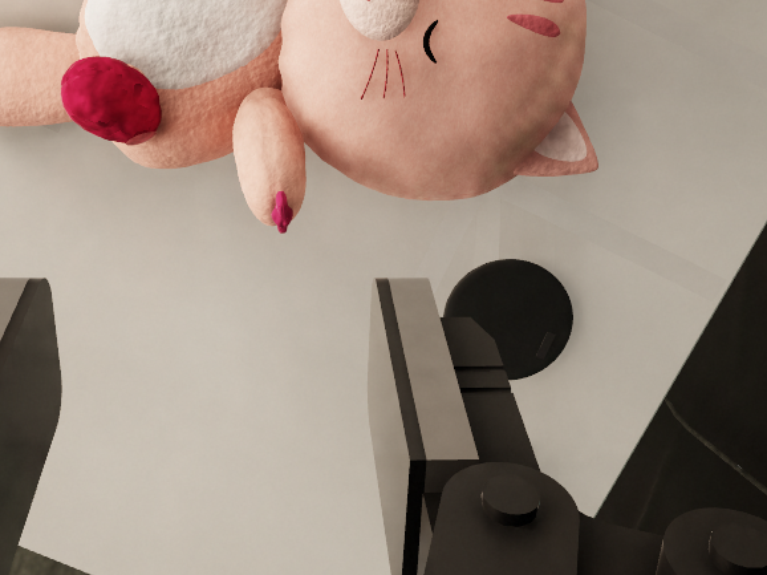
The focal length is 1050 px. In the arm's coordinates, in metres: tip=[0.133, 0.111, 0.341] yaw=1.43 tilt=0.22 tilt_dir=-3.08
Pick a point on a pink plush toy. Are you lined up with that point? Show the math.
Pink plush toy: pixel (230, 15)
Where the gripper would land: (287, 86)
Error right in the picture ~ -0.020 m
Error up in the picture ~ 0.024 m
Picture right, in the arm's axes = (cos(yaw), sin(yaw)) = (cos(1.43), sin(1.43)) = (0.140, 0.990)
Picture up, in the arm's axes = (-sin(yaw), cos(yaw)) = (-0.990, 0.140)
Move = error right * picture right + error up * picture up = -0.020 * (0.140, 0.990) + 0.024 * (-0.990, 0.140) = (-0.027, -0.016) m
New position = tip + move = (0.133, 0.111) + (-0.027, -0.016) = (0.106, 0.095) m
Length of the move = sqrt((-0.027)**2 + (-0.016)**2) = 0.031 m
Lined up (within 0.02 m)? 0.031 >= 0.02, so no
